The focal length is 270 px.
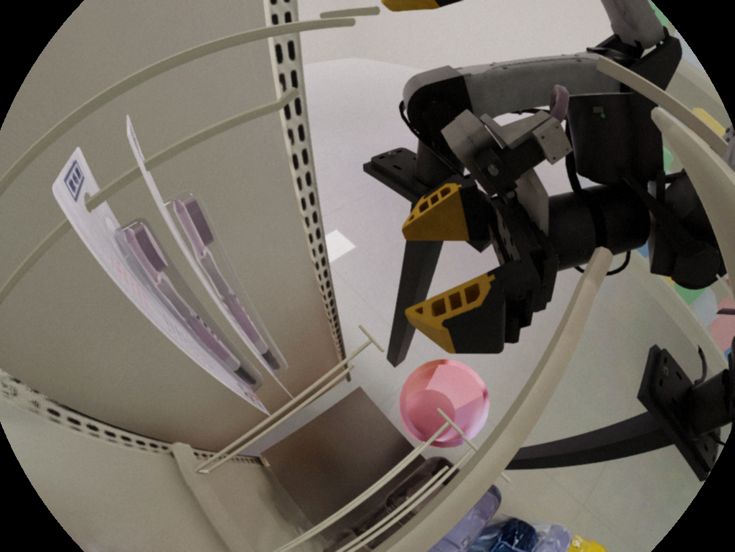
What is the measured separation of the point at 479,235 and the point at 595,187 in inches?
4.57

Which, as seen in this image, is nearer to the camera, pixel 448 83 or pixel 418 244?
pixel 448 83

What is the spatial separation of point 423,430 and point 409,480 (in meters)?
0.265

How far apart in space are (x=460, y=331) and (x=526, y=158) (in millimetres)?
100

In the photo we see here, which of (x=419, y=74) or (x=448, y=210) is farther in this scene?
(x=419, y=74)

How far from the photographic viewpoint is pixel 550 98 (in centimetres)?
14.0

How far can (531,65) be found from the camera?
0.180 metres

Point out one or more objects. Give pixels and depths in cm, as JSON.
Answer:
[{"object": "lilac toothbrush packet", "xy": [214, 267], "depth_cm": 11.5}]

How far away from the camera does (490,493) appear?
0.401m

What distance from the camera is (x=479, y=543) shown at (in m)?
0.345

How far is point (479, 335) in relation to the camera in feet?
0.489

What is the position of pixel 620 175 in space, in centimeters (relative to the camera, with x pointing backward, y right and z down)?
(-11.3, 16.4, -6.5)

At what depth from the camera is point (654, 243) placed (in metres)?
0.107

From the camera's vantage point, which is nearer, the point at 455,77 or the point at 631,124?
the point at 631,124

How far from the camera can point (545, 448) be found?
40.1 cm

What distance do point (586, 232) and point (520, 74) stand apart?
0.583ft

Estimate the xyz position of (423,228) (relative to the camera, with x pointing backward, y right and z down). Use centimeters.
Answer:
(-23.3, 4.9, -4.1)

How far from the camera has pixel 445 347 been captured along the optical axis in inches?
6.52
